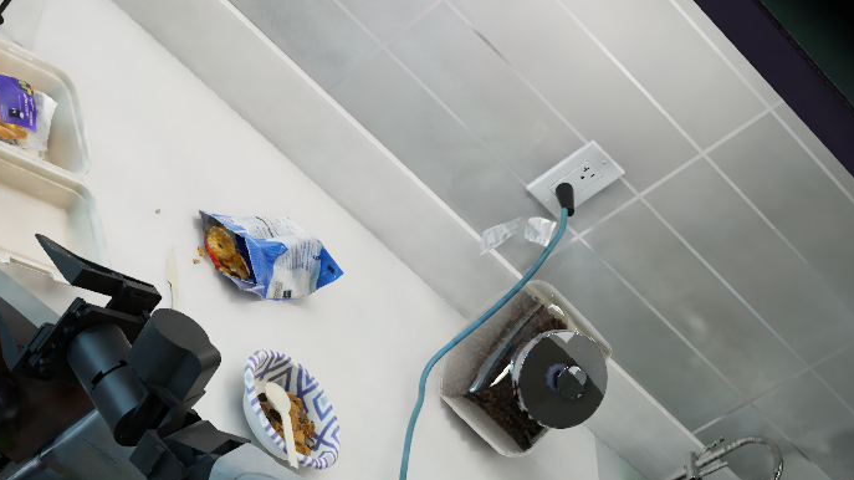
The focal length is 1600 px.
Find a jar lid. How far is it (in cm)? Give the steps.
Position in the image: (567, 398)
Opposite edges: (560, 329), (560, 429)
Size in the image = 429 − 329 = 100 px
Actual size ≈ 12.8 cm
Depth = focal length × actual size ÷ size in the image = 1600 × 12.8 ÷ 100 = 204.8 cm
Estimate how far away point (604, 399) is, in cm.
240.1
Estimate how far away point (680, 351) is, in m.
2.347
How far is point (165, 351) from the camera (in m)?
1.374
